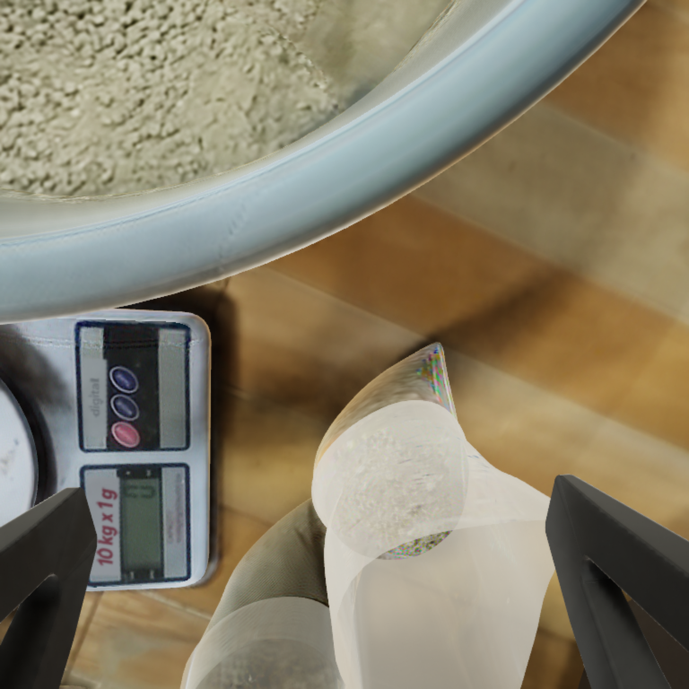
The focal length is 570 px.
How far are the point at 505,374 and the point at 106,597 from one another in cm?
25.7

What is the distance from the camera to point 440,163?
0.394 ft

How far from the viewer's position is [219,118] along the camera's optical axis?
194mm

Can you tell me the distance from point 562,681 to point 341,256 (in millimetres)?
285

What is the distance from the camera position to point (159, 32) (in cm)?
21.7

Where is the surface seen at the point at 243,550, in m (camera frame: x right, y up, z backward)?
(-0.057, -0.116, -0.320)

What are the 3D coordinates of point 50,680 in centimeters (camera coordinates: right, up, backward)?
(-4.6, -5.3, -9.0)

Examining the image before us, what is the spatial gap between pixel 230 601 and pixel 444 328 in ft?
0.560

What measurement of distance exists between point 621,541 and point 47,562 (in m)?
0.087

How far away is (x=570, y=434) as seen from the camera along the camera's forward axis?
31.3cm

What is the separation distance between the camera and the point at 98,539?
0.293 m

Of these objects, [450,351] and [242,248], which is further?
[450,351]

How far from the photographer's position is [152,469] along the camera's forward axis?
290mm

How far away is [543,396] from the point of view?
0.309 m

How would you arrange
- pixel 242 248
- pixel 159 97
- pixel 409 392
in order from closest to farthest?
pixel 242 248 → pixel 159 97 → pixel 409 392

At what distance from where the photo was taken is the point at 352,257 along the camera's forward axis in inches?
11.53

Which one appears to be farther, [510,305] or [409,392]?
[510,305]
